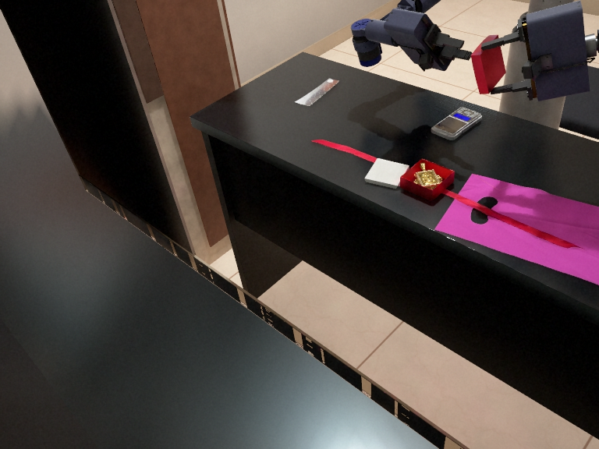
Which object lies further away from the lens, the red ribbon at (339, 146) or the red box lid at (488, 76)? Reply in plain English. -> That would be the red ribbon.
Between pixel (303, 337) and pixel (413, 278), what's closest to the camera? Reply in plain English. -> Going with pixel (413, 278).
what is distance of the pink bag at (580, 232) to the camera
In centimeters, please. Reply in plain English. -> Depth: 96.1 centimeters.
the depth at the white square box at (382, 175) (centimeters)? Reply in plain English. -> 113.2 centimeters or so.
